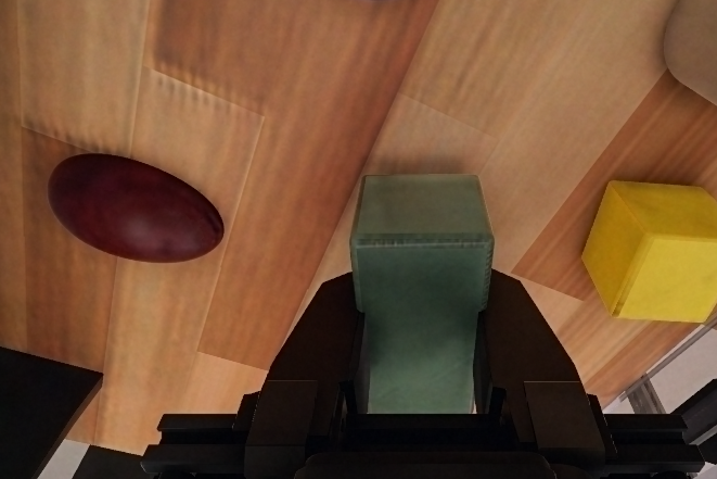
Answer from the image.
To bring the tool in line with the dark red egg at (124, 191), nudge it left.
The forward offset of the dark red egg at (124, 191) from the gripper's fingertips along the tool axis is 2 cm.
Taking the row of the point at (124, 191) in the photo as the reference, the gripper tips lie below it.
